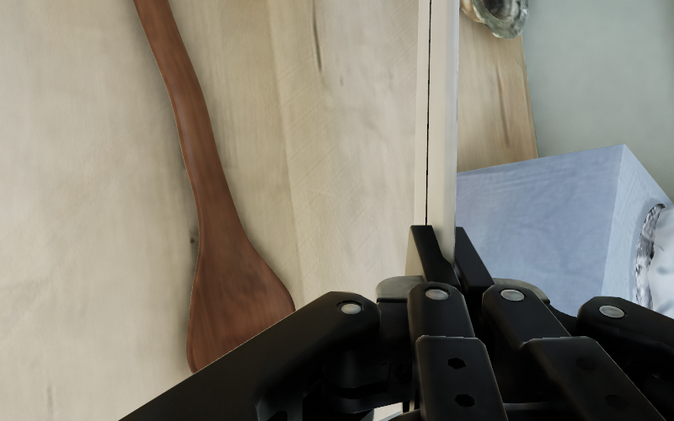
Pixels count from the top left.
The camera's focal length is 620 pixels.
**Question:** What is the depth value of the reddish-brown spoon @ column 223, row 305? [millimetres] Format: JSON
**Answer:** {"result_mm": 316}

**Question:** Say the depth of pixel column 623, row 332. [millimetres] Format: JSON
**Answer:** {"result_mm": 119}

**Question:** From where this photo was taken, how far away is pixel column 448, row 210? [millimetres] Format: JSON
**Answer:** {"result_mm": 149}

